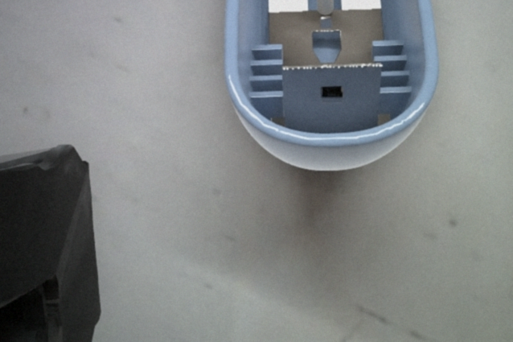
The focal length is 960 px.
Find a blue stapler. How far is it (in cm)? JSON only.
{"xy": [338, 29], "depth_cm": 13.6}
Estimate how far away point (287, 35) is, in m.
0.136
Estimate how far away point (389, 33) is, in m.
0.140
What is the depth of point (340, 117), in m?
0.126
